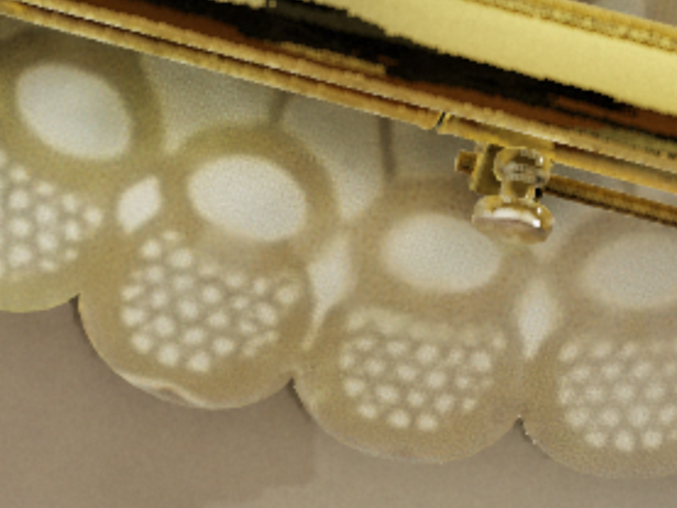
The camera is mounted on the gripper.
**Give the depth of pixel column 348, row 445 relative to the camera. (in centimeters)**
16 centimeters

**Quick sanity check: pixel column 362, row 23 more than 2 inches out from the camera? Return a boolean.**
True

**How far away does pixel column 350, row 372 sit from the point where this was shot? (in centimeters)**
16 centimeters

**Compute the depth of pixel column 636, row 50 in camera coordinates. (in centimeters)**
10 centimeters

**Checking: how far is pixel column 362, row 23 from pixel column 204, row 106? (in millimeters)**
61 millimeters

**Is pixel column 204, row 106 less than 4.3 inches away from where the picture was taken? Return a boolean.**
False

